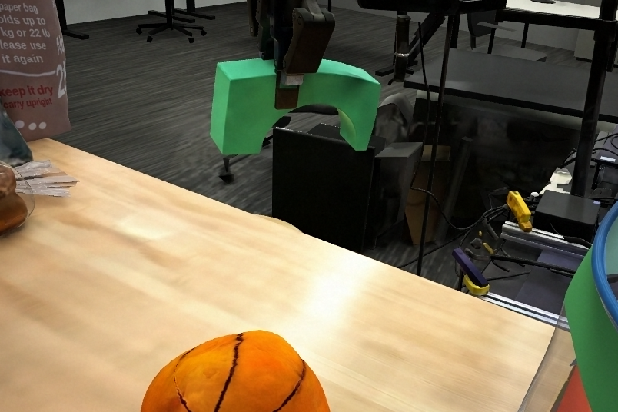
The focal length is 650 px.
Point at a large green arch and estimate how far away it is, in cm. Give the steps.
Position in the image: (230, 132)
Opposite edges: (252, 59), (252, 153)
Span in the image = 153 − 59 = 94 px
Physical span ≈ 8.2 cm
Depth = focal length × physical span / span in the image = 650 × 8.2 / 94 = 56.7 cm
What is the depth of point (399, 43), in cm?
109.6
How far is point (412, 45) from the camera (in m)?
1.158
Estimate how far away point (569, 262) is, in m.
1.121
